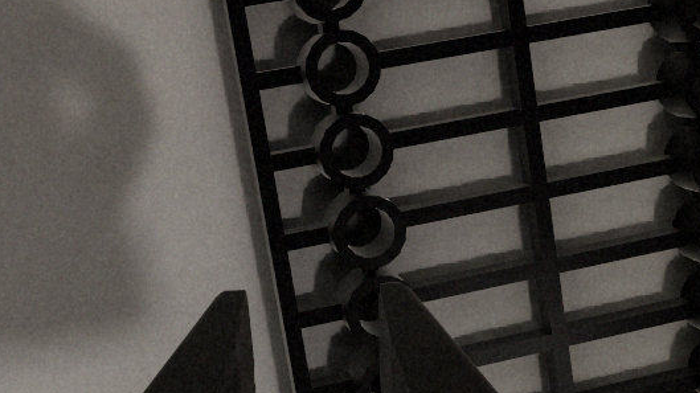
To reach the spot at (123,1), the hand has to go left.
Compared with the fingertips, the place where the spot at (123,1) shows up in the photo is higher.
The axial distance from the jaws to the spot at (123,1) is 0.077 m.
